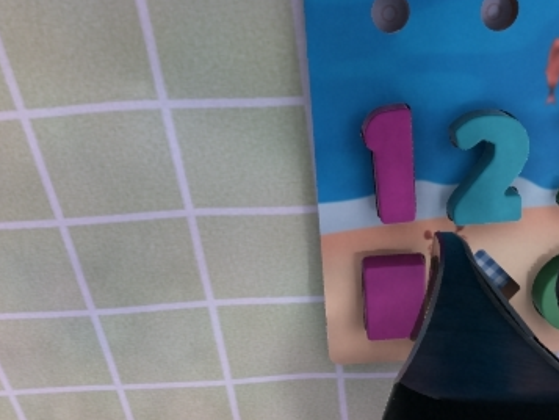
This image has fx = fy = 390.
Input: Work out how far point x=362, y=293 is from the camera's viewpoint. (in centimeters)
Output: Somewhere near 14.6 centimeters.
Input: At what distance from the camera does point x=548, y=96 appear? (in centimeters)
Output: 10.8 centimeters, roughly.
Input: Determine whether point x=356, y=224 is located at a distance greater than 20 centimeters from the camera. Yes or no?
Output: No.
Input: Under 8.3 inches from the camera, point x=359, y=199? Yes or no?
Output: Yes.
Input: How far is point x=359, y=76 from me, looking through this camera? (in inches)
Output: I'd say 4.6 inches.
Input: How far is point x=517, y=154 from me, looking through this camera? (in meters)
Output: Approximately 0.111 meters.
